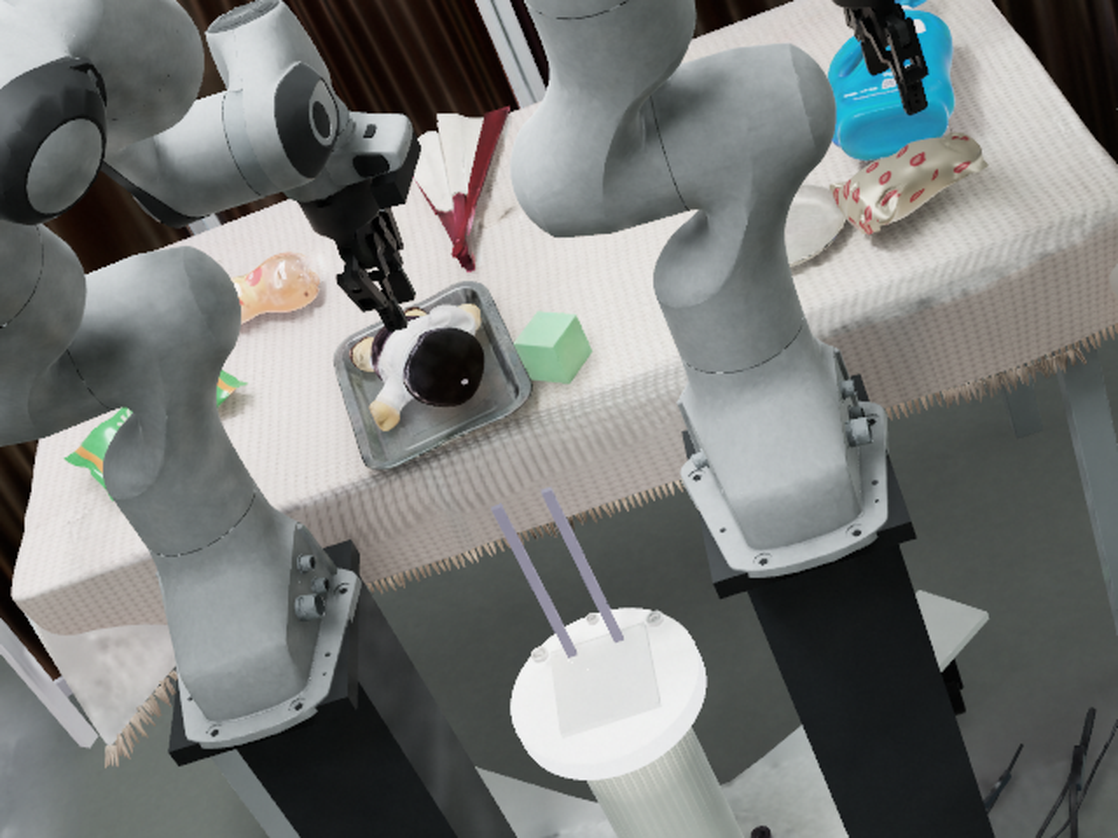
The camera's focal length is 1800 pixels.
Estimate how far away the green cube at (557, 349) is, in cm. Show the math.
Physical size ≈ 7.0 cm
Opposite edges: (525, 325), (581, 367)
Apparent size = sqrt((581 - 525)^2 + (367 - 325)^2) = 70 px
Depth = focal length * physical size / apparent size = 1800 * 7.0 / 70 = 180.0 cm
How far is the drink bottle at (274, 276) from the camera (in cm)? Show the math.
Physical size ≈ 6.4 cm
Opposite edges: (269, 256), (283, 312)
Apparent size = sqrt((283 - 269)^2 + (312 - 256)^2) = 58 px
Depth = focal length * physical size / apparent size = 1800 * 6.4 / 58 = 198.6 cm
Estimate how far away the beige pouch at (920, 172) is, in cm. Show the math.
Physical size ≈ 15.2 cm
Opposite edges: (842, 214), (978, 143)
Apparent size = sqrt((978 - 842)^2 + (214 - 143)^2) = 153 px
Depth = focal length * physical size / apparent size = 1800 * 15.2 / 153 = 178.8 cm
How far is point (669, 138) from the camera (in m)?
1.34
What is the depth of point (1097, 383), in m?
1.91
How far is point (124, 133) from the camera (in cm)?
133.1
